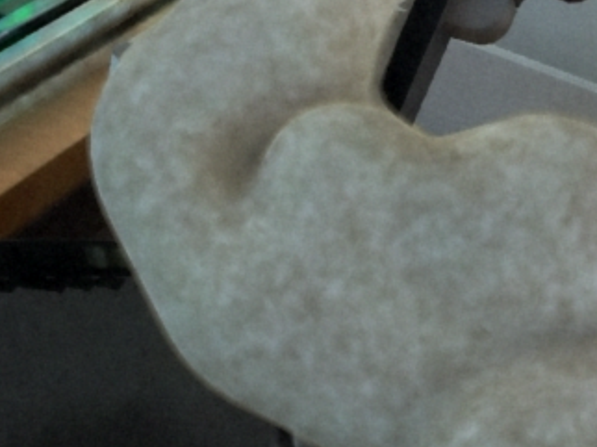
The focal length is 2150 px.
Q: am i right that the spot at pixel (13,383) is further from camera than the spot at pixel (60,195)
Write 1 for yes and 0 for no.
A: 0
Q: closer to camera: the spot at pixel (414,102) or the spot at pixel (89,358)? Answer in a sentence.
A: Looking at the spot at pixel (414,102) and the spot at pixel (89,358), the camera sits closer to the spot at pixel (414,102).
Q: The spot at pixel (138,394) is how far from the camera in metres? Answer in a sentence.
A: The depth of the spot at pixel (138,394) is 0.629 metres.
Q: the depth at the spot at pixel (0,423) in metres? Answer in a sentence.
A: From the lens, the spot at pixel (0,423) is about 0.623 metres away.
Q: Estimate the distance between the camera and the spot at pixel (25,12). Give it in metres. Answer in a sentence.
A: The estimated depth of the spot at pixel (25,12) from the camera is 1.167 metres.
